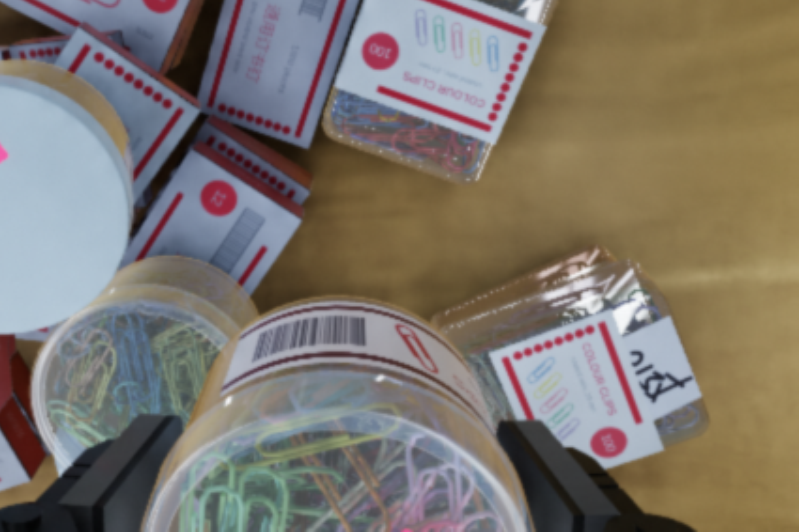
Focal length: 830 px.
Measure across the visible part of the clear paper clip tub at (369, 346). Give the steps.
Physical span ≈ 4.6 cm
Edges: (214, 359), (471, 370)
Span in the image = sqrt((471 - 214)^2 + (370 - 359)^2) = 257 px
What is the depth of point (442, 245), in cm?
28.4
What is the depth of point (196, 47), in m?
0.27
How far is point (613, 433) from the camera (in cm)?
24.3
